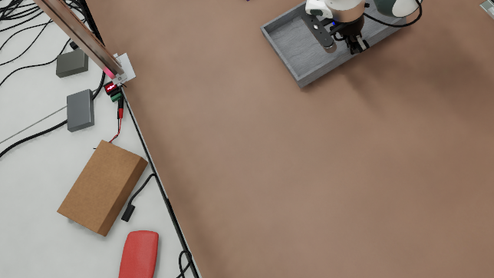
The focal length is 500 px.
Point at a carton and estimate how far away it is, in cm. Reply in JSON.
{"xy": [110, 177], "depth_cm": 123.6}
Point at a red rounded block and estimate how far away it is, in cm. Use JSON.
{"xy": [135, 265], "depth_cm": 113.6}
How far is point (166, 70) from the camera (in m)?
1.42
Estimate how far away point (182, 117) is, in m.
1.33
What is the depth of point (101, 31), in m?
1.54
